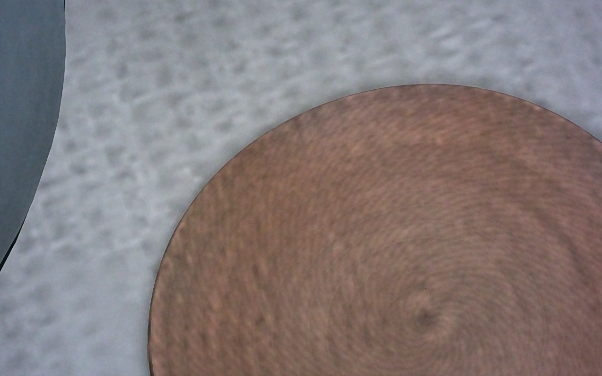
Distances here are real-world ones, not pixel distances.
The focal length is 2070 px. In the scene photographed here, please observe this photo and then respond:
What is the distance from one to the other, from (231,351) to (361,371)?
37 mm

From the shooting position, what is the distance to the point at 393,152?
0.607m

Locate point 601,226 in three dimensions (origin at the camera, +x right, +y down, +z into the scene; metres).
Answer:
(0.087, 0.011, 0.597)

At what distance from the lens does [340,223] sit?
599 mm

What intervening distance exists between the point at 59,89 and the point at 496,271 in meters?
0.312

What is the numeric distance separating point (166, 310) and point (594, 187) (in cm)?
12.9

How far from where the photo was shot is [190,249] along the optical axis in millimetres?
597

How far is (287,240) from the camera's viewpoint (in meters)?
0.597

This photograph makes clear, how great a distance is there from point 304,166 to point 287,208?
14mm

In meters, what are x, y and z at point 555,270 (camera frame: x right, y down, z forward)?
(0.073, 0.024, 0.591)

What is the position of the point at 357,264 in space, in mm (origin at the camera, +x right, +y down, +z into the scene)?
(16, 22, 594)

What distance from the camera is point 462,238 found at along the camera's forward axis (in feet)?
1.955

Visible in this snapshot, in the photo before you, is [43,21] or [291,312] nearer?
[43,21]

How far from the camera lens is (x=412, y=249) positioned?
0.595 m

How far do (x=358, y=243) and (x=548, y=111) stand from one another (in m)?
0.070

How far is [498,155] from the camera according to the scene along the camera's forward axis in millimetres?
606

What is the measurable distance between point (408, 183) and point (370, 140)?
1.8 cm

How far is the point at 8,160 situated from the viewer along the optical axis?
0.911 ft

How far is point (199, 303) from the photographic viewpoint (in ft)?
1.936

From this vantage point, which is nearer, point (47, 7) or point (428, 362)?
point (47, 7)

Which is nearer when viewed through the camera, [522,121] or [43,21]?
[43,21]
